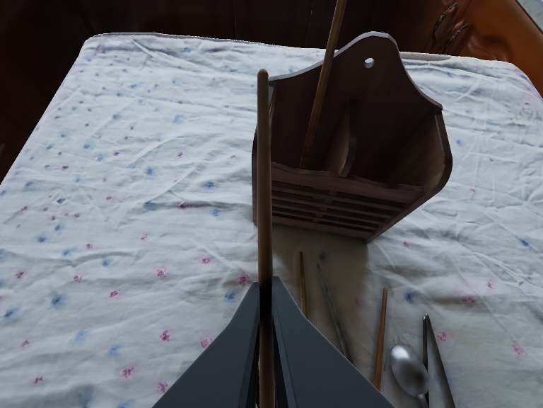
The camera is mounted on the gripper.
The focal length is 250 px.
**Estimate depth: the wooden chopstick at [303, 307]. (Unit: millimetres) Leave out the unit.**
251

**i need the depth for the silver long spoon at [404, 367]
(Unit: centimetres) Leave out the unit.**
22.8

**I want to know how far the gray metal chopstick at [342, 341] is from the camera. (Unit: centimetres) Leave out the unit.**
23.7

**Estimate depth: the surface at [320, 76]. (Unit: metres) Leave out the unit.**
0.180

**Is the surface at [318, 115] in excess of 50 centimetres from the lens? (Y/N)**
N

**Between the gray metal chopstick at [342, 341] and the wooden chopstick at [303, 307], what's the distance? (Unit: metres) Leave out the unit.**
0.047

